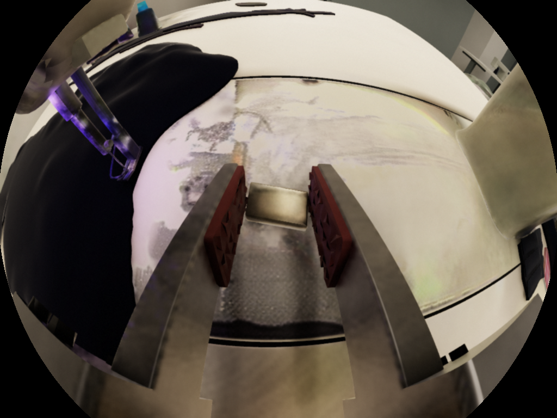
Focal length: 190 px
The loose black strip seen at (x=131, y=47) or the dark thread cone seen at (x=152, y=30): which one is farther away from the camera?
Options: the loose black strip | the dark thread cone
the dark thread cone
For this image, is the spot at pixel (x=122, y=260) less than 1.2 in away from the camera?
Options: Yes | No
No
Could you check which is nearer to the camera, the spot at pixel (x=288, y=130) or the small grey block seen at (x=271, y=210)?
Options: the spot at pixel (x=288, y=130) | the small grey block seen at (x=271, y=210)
the small grey block seen at (x=271, y=210)
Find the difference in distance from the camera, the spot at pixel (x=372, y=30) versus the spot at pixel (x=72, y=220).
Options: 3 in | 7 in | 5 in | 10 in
7 in
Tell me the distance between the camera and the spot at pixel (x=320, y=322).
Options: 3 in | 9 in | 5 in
3 in
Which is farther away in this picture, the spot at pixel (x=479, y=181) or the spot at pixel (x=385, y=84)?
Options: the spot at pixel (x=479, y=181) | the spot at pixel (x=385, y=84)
the spot at pixel (x=385, y=84)
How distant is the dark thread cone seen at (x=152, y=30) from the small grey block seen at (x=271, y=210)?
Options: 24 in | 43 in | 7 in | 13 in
24 in
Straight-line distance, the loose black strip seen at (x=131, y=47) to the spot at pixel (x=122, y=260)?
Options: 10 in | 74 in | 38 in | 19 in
19 in
